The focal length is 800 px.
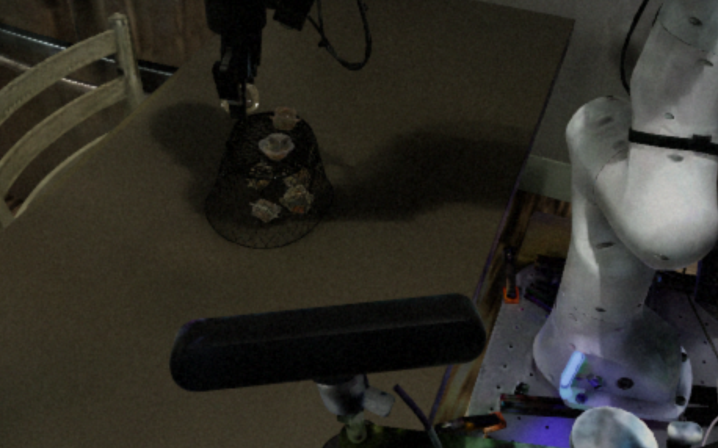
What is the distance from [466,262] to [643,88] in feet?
1.178

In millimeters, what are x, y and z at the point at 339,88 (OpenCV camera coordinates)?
(-35, -241, 1423)

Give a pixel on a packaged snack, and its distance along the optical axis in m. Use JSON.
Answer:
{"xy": [284, 143], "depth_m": 1.063}

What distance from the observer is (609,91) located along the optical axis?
2340 millimetres

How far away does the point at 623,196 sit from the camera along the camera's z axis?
0.879 m

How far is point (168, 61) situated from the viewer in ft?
6.169

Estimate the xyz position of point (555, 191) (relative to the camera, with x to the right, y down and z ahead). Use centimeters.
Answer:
(64.5, -10.5, 262.0)

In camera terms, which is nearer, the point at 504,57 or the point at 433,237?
the point at 433,237

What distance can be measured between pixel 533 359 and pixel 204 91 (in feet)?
2.345

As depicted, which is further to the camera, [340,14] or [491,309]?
[491,309]

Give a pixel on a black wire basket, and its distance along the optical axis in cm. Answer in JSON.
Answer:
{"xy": [228, 148], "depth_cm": 110.4}

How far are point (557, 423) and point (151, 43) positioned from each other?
1.270 meters

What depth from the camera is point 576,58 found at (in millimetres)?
2315

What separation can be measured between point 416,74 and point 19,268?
75.4 cm

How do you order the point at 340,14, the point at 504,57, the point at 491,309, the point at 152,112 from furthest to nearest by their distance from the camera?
1. the point at 491,309
2. the point at 340,14
3. the point at 504,57
4. the point at 152,112

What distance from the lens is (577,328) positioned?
106.3cm

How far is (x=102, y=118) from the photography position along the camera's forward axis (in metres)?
2.075

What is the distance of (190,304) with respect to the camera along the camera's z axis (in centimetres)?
103.3

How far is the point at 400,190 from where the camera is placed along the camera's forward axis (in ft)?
3.980

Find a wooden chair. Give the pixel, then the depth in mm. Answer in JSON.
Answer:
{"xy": [2, 108], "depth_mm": 1350}
